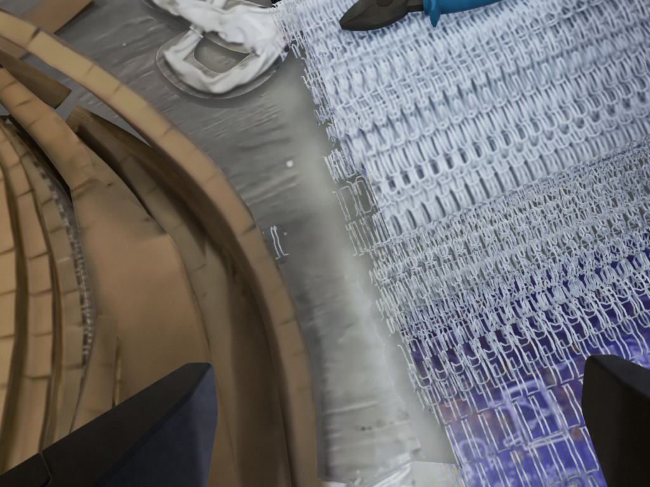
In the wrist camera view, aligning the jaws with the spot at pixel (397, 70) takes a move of 2.2 cm to the right and 2.8 cm up.
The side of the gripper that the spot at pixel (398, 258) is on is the right.
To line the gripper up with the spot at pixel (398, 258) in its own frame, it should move 2.2 cm to the right and 7.0 cm down.
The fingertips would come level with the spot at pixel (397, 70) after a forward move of 30.7 cm.
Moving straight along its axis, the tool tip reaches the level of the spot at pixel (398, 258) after 25.9 cm.
